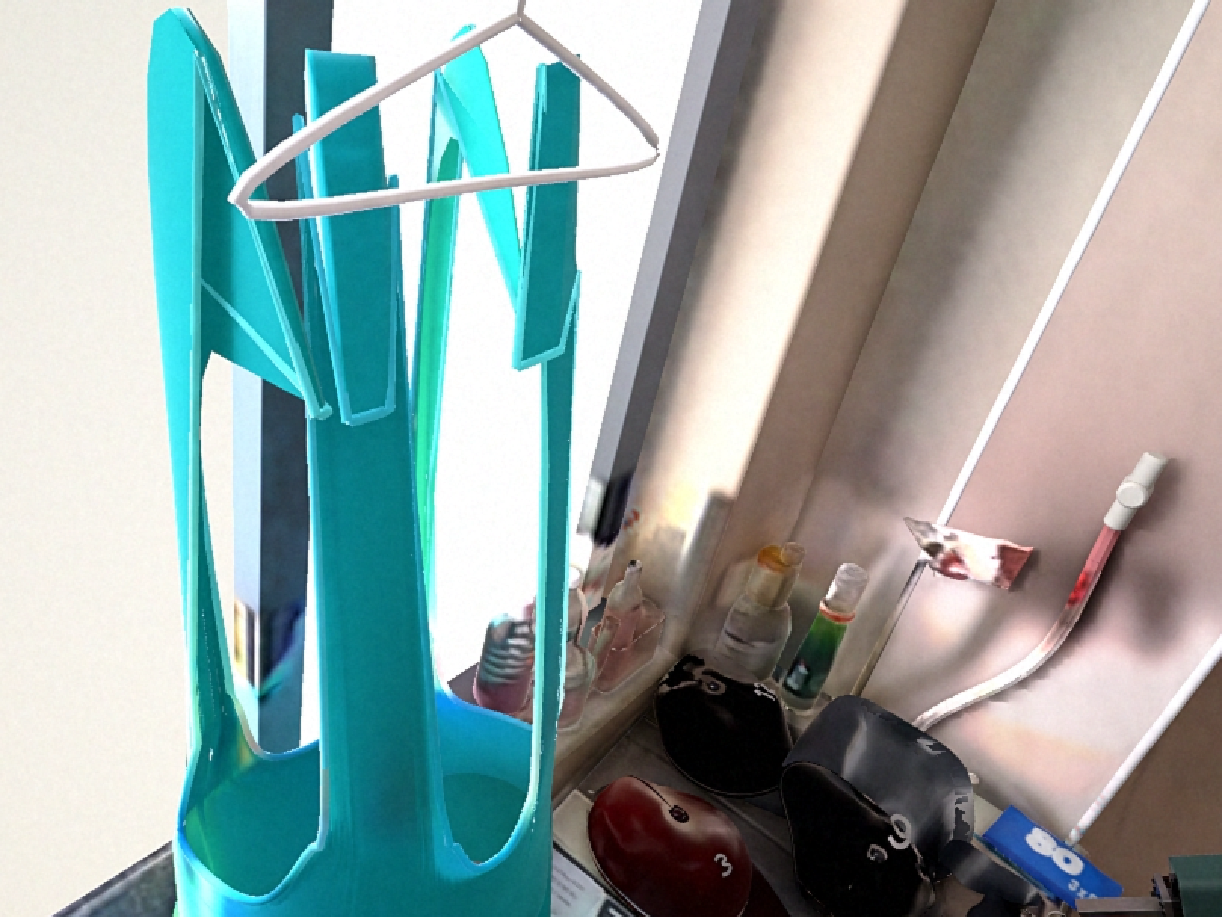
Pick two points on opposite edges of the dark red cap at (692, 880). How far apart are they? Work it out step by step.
Real size ≈ 12.7 cm
Edge pixels: (639, 913), (747, 847)
Size in the image = √((747 - 639)² + (913 - 847)²) = 127 px
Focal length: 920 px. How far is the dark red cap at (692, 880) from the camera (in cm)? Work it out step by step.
Depth = focal length × real size / size in the image = 920 × 12.7 / 127 = 92.0 cm
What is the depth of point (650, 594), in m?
1.130
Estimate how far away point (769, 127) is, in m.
0.848
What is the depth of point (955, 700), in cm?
105.7
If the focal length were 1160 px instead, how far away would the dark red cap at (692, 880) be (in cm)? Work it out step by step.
Depth = focal length × real size / size in the image = 1160 × 12.7 / 127 = 116.0 cm
